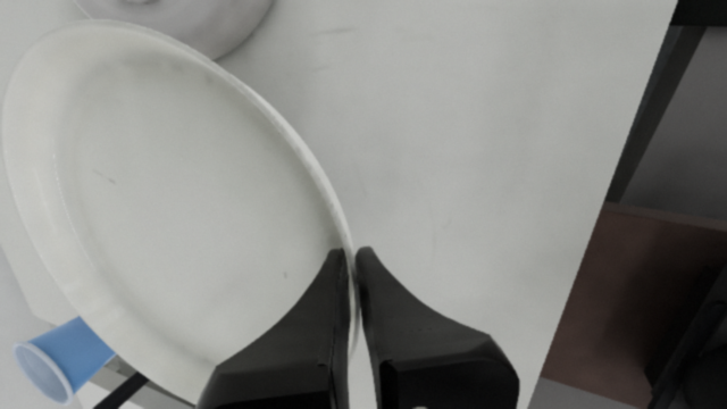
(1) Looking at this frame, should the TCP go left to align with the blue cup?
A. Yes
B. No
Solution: A
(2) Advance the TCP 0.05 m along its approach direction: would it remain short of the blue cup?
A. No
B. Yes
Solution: B
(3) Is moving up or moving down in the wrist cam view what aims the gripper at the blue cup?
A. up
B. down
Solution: B
